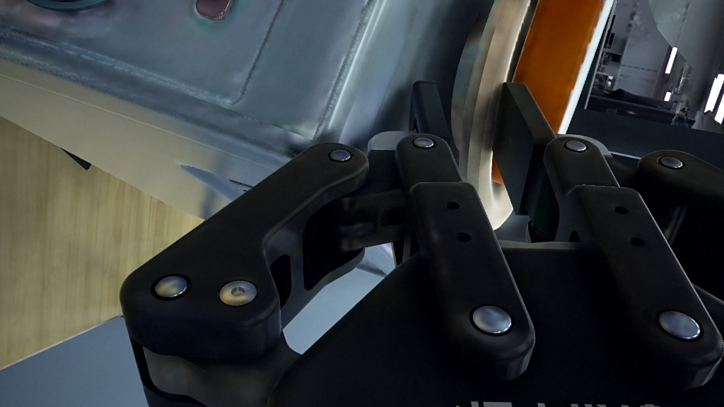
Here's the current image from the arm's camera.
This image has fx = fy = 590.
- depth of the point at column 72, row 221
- Roughly 394 mm.
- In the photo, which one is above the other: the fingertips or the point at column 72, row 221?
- The fingertips appear above the point at column 72, row 221 in the photo.
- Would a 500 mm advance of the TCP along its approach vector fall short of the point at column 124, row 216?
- No
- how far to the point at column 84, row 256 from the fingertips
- About 334 mm.
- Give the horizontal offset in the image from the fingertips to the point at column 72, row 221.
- 224 mm to the left to line up with the point at column 72, row 221.
